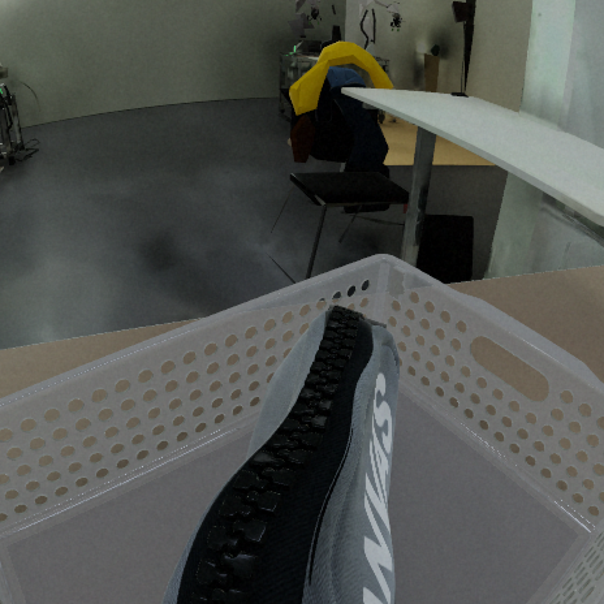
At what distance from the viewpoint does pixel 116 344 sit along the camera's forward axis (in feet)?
1.08

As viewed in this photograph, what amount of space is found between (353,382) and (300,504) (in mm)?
54

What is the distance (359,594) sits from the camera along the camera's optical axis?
0.13 metres

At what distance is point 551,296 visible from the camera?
1.375 ft

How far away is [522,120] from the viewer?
139.2 cm

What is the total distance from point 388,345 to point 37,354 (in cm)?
25.4

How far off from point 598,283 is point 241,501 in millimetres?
482

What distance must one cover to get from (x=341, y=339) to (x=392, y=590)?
10.8cm

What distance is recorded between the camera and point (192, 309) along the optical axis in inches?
76.40

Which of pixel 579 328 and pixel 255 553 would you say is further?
pixel 579 328

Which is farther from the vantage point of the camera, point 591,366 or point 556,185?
point 556,185

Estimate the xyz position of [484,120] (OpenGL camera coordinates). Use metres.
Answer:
(0.542, 0.536, -1.272)

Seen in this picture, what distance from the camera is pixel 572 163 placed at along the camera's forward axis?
0.96m

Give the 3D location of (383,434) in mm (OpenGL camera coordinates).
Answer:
(40, -63, -222)

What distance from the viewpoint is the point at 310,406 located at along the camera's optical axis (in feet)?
0.50

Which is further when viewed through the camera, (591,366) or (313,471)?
(591,366)

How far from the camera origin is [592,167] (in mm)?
963
